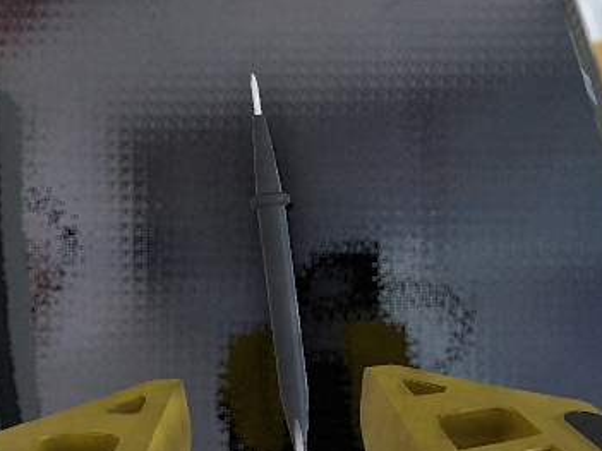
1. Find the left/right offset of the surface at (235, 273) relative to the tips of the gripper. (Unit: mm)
7 mm to the left
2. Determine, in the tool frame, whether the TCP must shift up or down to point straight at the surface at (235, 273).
down
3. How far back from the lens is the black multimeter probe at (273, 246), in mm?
151 mm
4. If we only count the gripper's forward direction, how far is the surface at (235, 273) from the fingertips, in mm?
68 mm
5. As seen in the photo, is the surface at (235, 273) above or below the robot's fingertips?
above
